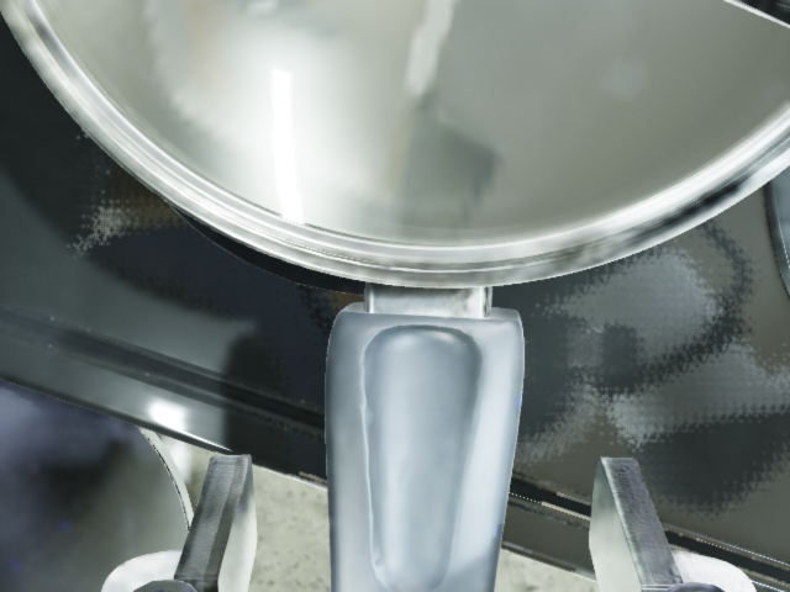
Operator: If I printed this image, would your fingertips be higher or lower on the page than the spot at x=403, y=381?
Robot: lower
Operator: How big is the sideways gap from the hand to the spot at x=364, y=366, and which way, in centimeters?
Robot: left by 1.1
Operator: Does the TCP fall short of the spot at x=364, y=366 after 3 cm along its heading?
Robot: no
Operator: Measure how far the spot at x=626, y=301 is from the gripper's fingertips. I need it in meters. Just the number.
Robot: 0.114
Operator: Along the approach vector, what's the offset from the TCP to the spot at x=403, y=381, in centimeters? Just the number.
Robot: 1.8
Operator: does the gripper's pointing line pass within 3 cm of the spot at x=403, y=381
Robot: yes
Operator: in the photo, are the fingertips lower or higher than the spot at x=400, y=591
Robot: higher
